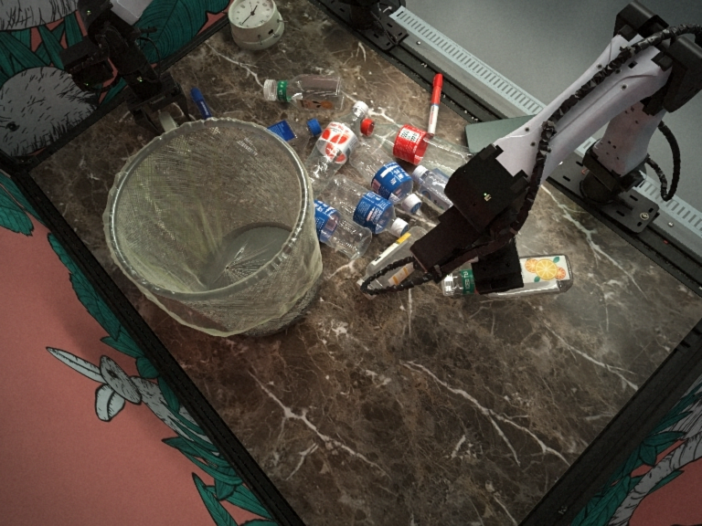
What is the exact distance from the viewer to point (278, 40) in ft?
3.728

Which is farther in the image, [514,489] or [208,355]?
[208,355]

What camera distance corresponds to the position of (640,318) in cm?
84.1

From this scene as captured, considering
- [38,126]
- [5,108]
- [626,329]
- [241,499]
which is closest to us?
[241,499]

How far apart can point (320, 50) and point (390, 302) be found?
0.591m

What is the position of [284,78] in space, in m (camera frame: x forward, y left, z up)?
(1.096, 0.142, 0.394)

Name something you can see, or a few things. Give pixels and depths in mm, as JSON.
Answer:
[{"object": "clear plastic container", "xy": [313, 88], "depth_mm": 1011}, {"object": "clear plastic bottle", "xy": [369, 215], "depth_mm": 894}]

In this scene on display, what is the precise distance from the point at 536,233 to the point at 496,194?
416 millimetres

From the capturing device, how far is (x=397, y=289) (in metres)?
0.607

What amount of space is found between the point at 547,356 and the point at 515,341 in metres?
0.053

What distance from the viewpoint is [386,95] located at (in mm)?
1054

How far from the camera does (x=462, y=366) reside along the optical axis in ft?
2.764

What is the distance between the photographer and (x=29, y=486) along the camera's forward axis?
40.7 centimetres

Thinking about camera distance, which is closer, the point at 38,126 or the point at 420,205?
the point at 420,205

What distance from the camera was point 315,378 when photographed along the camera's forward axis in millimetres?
860

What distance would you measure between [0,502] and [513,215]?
50.9 centimetres

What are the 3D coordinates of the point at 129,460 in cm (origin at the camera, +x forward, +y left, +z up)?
(57.7, 24.9, -22.3)

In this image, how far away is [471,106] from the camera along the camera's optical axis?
40.24 inches
